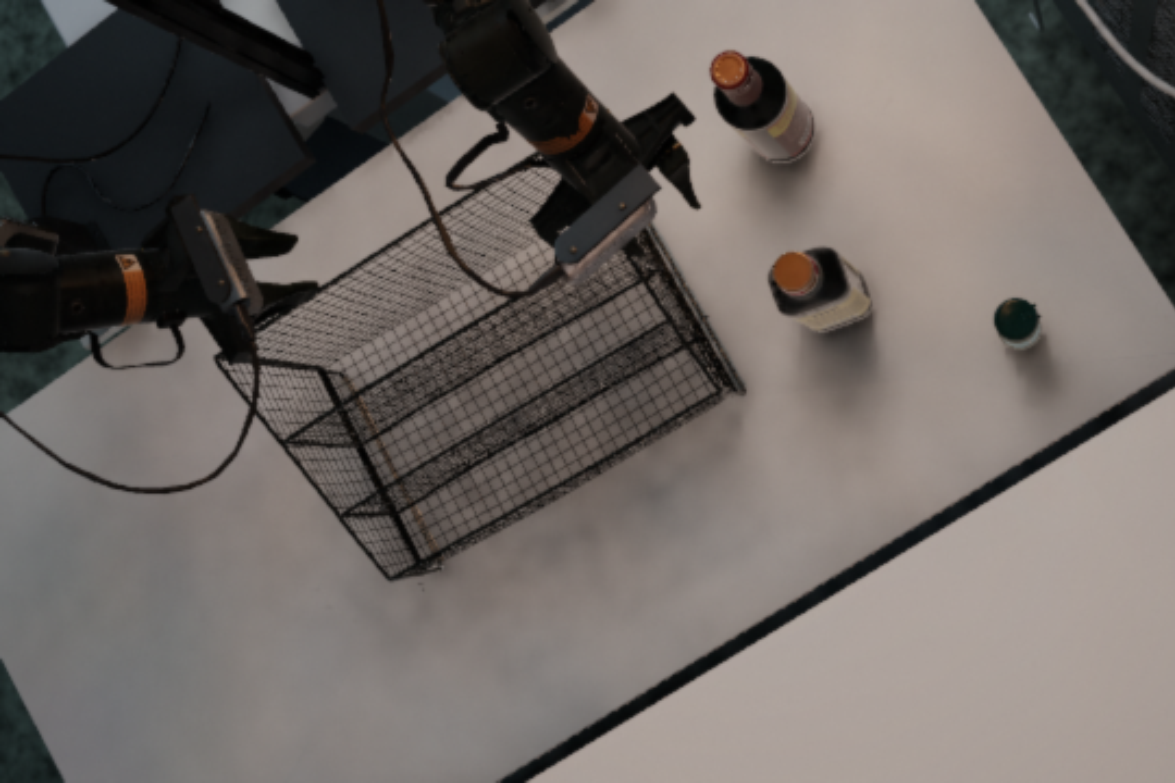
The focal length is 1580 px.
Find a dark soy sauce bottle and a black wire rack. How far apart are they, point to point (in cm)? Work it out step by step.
Dark soy sauce bottle: at (753, 94), depth ≈ 129.5 cm
Black wire rack: at (712, 357), depth ≈ 144.8 cm
Offset in the image plane ≈ 21.5 cm
Depth offset = 144.8 - 129.5 = 15.3 cm
Straight-line distance = sqrt(offset in the image plane^2 + depth offset^2) = sqrt(21.5^2 + 15.3^2) = 26.4 cm
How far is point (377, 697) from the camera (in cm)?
156.4
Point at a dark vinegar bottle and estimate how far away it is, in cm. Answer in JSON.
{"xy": [830, 286], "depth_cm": 127.9}
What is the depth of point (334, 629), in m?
1.578
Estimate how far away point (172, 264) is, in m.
1.182
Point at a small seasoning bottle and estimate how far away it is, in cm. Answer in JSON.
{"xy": [1017, 331], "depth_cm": 133.4}
